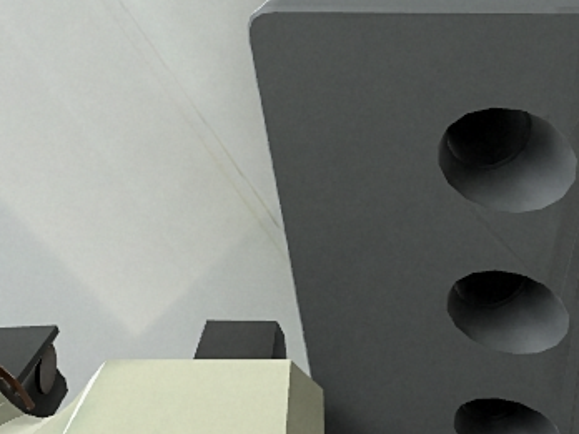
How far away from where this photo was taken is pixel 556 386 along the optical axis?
116 mm

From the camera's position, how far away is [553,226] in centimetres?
9.9

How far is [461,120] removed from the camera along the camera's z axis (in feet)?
0.374

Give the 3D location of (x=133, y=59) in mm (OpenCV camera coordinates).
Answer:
(-32, -33, 153)

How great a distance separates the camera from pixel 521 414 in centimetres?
13.3

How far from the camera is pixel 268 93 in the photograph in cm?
10.4

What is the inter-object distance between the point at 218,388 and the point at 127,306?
4.60 inches

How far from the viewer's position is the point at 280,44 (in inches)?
3.86

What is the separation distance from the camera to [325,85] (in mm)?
99

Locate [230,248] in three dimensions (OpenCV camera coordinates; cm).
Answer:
(-1.3, 0.7, 17.6)

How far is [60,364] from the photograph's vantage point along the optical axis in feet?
0.766

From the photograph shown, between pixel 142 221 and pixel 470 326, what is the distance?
91 millimetres
